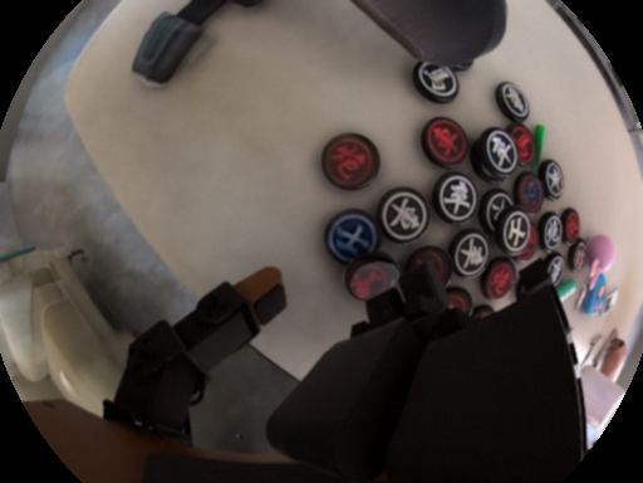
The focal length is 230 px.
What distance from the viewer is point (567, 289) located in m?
0.165

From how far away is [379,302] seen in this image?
0.151 metres

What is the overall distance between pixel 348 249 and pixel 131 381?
0.163m

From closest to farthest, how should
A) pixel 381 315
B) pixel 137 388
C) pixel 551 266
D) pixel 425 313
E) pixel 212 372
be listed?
pixel 425 313 → pixel 137 388 → pixel 381 315 → pixel 551 266 → pixel 212 372

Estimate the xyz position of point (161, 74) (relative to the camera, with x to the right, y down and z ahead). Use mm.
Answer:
(-158, -164, 151)

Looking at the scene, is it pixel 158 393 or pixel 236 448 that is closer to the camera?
pixel 158 393

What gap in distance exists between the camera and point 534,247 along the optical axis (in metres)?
0.166

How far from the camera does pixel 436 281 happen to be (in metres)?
0.131

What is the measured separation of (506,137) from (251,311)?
0.234 meters

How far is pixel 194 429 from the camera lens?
318 millimetres

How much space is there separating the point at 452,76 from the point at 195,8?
27.6 centimetres

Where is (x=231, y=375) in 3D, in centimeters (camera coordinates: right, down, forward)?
(-12.9, 19.2, 28.2)

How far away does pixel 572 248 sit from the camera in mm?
166

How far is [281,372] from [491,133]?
35.2 cm

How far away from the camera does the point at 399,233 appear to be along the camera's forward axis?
0.560 feet

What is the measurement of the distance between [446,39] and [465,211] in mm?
130

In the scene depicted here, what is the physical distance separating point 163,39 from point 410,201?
0.878 feet

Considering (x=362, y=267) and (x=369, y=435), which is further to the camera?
(x=362, y=267)

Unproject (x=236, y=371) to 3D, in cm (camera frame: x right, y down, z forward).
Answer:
(-11.9, 18.3, 28.0)

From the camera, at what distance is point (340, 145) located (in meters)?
0.162

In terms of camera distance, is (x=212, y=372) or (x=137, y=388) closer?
(x=137, y=388)

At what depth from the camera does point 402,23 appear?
0.283 ft

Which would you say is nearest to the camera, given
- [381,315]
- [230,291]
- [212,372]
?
[230,291]
